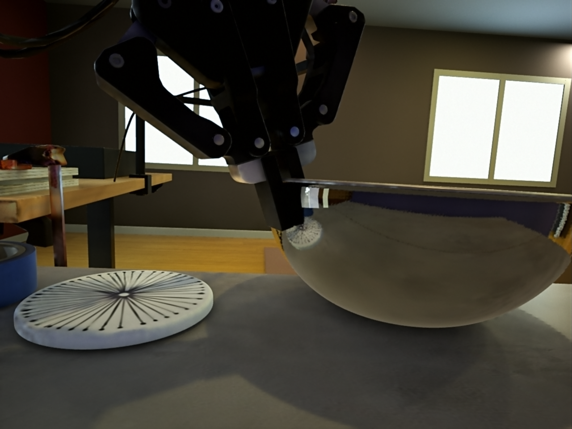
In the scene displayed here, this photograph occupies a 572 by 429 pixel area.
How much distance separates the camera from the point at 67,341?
6.41 inches

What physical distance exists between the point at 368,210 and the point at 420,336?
0.090 metres

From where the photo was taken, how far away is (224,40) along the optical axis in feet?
0.484

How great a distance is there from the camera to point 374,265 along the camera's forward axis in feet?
0.521

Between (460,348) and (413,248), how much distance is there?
2.97 inches

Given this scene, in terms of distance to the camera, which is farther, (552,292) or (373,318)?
(552,292)

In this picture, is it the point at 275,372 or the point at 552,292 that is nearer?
the point at 275,372

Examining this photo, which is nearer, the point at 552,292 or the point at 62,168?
the point at 552,292

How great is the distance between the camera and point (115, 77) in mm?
136

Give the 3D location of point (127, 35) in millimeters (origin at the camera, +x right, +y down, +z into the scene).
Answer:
(-63, -72, 144)

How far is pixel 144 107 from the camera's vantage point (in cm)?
14.2

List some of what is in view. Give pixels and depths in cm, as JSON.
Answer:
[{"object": "silver bowl", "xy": [438, 241], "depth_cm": 14.6}, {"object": "white slotted disc", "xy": [130, 298], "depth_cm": 20.8}]

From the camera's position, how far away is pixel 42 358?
15.8 cm

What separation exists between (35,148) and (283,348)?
565 mm

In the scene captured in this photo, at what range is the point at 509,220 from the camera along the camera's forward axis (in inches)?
5.59

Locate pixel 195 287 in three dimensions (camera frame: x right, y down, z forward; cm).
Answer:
(-5.9, 4.7, 23.3)

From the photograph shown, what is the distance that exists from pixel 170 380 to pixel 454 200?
0.134 m

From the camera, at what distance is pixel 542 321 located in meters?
0.227
